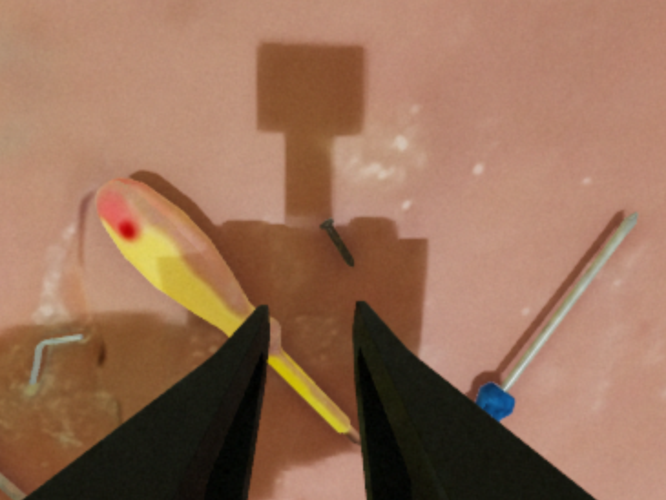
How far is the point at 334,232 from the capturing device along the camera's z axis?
14.6cm

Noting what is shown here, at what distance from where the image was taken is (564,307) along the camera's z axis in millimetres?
151

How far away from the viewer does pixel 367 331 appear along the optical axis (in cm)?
8.6

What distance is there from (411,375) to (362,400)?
3.3 centimetres

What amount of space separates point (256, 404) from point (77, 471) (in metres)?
0.053

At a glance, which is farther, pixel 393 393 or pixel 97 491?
pixel 393 393

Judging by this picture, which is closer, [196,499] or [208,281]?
[196,499]

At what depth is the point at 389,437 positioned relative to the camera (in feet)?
0.289

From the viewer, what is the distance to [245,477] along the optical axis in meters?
0.083

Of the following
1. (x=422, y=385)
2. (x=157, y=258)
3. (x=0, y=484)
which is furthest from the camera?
(x=0, y=484)

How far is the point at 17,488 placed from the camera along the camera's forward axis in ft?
0.495

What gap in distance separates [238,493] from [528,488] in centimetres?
6.8

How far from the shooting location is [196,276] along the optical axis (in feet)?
0.407

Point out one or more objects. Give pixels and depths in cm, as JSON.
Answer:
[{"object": "yellow screwdriver", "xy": [181, 265], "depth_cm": 12.2}]

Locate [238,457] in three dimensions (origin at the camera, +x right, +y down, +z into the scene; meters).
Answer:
(-0.025, 0.054, 0.085)

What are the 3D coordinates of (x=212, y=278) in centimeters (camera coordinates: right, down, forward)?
(-4.7, 1.2, 12.7)

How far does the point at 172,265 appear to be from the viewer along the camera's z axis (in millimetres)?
121

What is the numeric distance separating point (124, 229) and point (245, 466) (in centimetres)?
8.8
